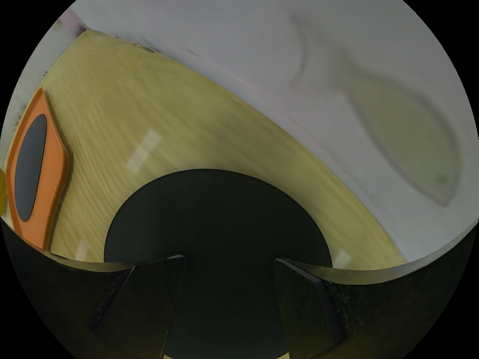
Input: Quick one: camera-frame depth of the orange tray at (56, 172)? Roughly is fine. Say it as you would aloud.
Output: four inches
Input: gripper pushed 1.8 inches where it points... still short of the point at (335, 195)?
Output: no
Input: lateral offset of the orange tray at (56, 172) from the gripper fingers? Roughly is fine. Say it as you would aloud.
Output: eight inches to the left
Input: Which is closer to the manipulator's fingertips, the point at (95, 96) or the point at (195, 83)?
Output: the point at (195, 83)
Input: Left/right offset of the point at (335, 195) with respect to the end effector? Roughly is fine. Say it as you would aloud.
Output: three inches to the right
